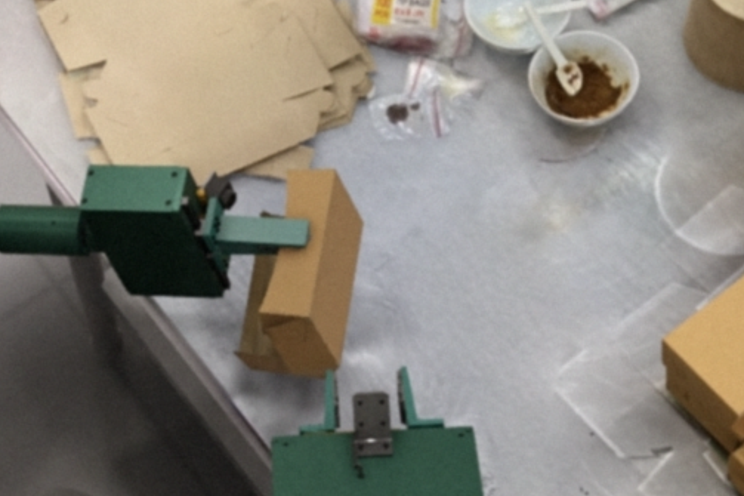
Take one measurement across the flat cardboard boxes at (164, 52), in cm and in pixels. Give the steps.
Physical size: about 18.8 cm
Edge pixels: (84, 93), (255, 8)
Size in the image = sqrt((255 - 84)^2 + (93 - 8)^2) = 191 px
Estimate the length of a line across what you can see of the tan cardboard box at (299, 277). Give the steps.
Physical size: about 18.2 cm
Edge pixels: (283, 374), (318, 169)
Size in the image = sqrt((318 - 283)^2 + (374 - 169)^2) = 208 px
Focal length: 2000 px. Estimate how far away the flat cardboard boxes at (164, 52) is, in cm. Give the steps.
Distance = focal length * physical size / size in the image = 2000 * 18.8 / 191 = 196.9 cm
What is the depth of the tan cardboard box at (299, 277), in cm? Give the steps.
Distance = focal length * physical size / size in the image = 2000 * 18.2 / 208 = 175.0 cm
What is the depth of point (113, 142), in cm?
190.0
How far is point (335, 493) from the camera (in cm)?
142.9
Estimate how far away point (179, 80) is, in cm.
192.4
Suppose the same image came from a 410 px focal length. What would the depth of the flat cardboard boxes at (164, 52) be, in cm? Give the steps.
Distance = focal length * physical size / size in the image = 410 * 18.8 / 191 = 40.4 cm
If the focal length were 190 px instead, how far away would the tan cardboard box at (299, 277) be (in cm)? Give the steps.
Distance = focal length * physical size / size in the image = 190 * 18.2 / 208 = 16.6 cm
